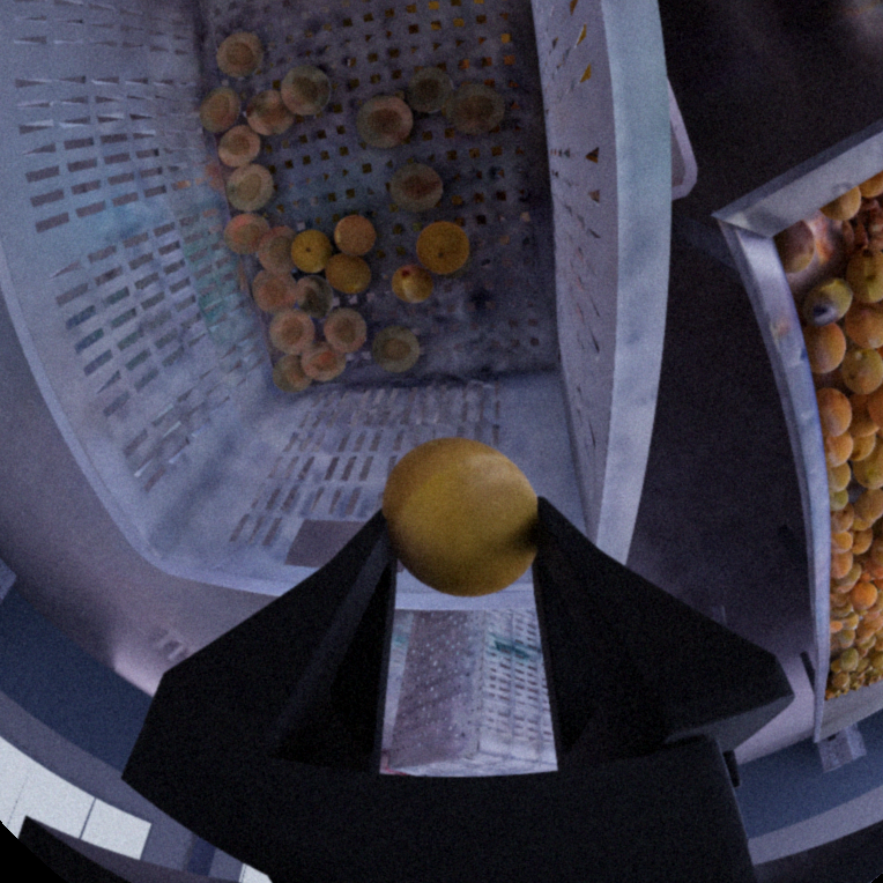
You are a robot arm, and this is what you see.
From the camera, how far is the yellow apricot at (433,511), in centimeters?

Close to 9.1 cm.

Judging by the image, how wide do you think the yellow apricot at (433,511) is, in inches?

About 1.4 in across.

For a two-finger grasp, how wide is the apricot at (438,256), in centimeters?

4.4 cm, roughly.

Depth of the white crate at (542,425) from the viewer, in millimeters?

I'd say 381 mm.

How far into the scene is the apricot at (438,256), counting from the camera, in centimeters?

The depth is 35.4 cm.

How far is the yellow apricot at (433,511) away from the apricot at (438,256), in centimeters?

Somewhere around 29.3 cm.

